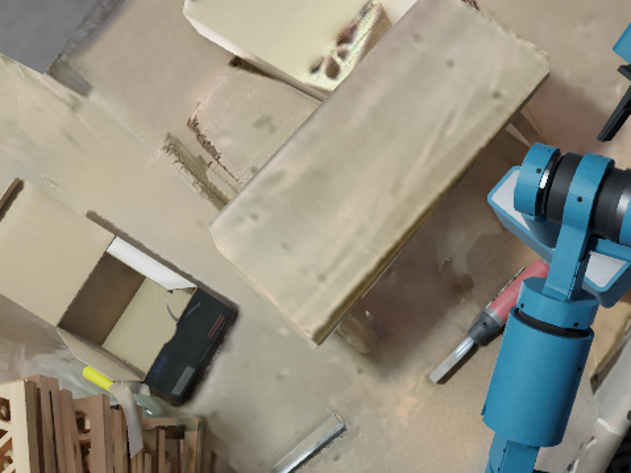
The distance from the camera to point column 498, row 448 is 78.6 cm.
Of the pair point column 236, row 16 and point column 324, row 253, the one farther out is point column 236, row 16.
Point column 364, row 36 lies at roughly 123.0 cm from the camera.
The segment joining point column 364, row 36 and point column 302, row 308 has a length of 41.0 cm.
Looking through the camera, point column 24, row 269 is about 116.9 cm away.
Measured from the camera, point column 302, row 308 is 100.0 cm away.
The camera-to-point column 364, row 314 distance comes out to 106.6 cm.
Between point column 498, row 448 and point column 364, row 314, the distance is 30.9 cm.
